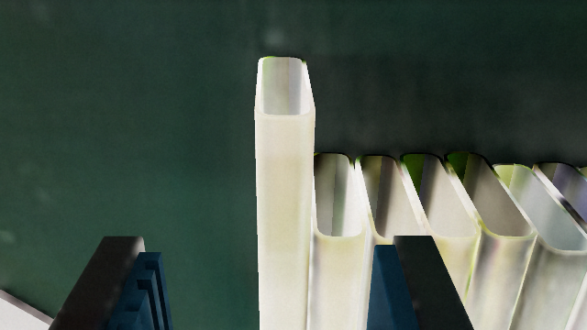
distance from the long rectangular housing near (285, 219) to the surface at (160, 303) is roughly 0.037 m
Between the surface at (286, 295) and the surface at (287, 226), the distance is 0.019 m.
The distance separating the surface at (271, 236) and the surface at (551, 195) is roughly 0.076 m.
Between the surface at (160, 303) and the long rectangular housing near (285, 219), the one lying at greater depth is the long rectangular housing near (285, 219).
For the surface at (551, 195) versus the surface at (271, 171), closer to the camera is the surface at (271, 171).
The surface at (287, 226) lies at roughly 0.106 m from the camera.
